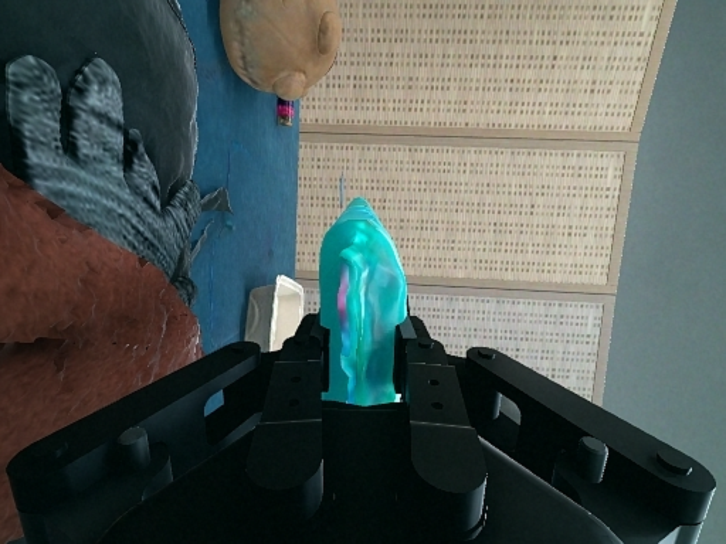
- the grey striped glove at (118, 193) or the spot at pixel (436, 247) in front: The grey striped glove at (118, 193).
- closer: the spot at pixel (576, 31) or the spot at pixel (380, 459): The spot at pixel (380, 459).
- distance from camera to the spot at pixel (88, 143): 16 cm.
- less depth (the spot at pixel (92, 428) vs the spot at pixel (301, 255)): The spot at pixel (92, 428).
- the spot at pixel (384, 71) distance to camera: 106 cm.
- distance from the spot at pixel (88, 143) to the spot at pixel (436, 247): 107 cm.
